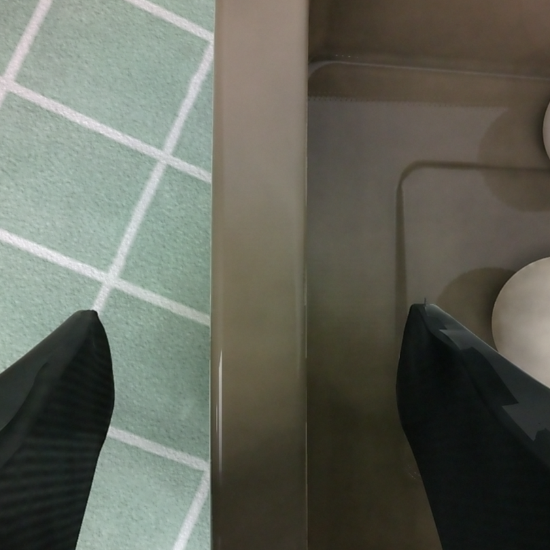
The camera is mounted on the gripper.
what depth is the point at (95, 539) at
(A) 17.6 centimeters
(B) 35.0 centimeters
A
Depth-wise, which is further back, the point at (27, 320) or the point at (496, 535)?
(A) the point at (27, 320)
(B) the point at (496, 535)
A
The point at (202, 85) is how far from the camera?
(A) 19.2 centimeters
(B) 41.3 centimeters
A
